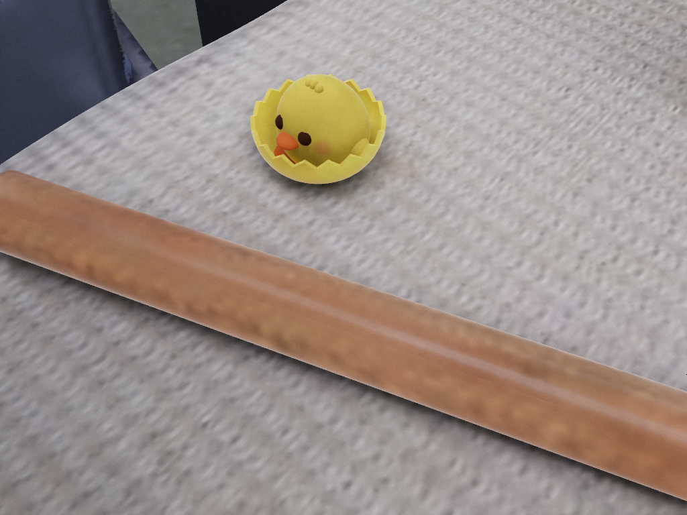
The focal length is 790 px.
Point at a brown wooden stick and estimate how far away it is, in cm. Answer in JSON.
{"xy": [502, 367], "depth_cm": 20.3}
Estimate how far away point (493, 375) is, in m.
0.202
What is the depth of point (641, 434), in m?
0.193
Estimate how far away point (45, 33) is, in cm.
43.9
